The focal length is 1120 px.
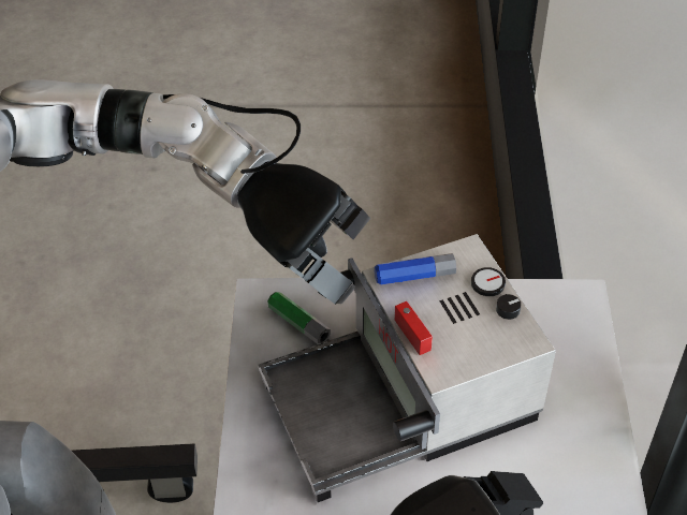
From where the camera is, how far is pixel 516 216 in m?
2.049

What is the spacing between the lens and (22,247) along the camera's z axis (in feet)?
7.378

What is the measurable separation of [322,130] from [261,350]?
4.507 ft

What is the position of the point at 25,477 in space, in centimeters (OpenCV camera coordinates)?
(-32.3, 22.4, 113.2)

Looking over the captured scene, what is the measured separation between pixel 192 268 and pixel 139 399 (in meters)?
0.318

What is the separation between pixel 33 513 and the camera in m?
1.159

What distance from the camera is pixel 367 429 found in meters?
1.058

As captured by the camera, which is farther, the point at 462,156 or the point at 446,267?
the point at 462,156

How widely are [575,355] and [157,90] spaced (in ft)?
5.403

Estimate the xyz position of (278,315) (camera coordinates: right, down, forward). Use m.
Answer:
(-0.069, 0.062, 1.182)

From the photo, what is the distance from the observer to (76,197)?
2.340 meters

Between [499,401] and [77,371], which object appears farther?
[77,371]

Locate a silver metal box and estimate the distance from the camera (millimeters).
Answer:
(495, 367), 991 millimeters

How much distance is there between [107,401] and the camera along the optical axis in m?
1.998

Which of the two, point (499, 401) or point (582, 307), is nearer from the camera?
point (499, 401)

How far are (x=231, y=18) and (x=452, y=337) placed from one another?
1.892 meters

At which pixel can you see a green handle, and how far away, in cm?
(274, 300), 117.2 cm

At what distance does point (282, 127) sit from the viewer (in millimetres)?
2481

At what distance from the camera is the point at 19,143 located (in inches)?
39.28
